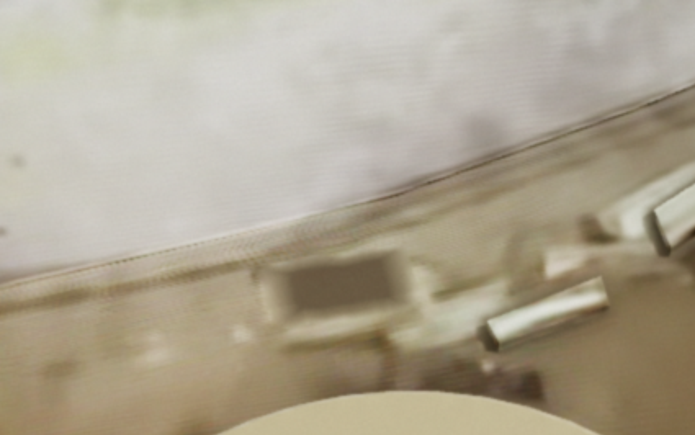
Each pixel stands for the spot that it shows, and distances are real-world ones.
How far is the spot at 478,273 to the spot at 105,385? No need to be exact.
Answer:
8 cm
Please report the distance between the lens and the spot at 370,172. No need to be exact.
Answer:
33 cm
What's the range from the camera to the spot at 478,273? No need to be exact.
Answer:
31 cm
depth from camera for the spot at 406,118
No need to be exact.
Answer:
32 cm
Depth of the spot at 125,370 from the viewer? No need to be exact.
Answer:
31 cm
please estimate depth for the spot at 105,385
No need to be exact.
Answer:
30 cm
